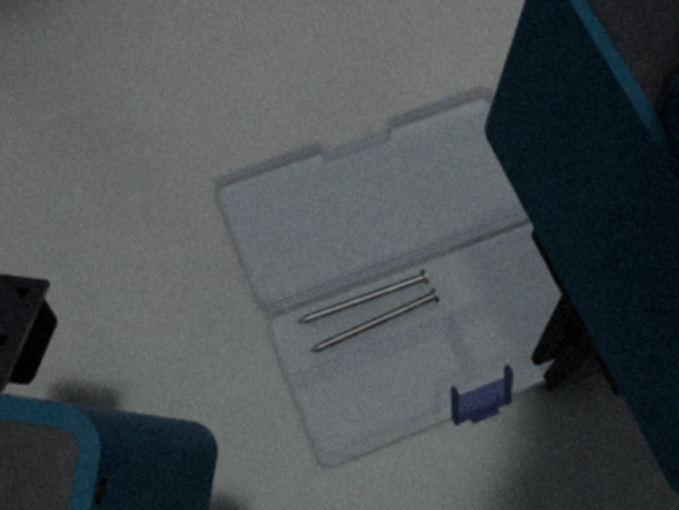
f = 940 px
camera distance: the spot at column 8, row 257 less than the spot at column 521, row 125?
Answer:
no
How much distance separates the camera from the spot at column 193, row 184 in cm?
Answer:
about 42.5 cm
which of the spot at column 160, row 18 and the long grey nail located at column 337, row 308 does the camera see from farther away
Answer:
the spot at column 160, row 18
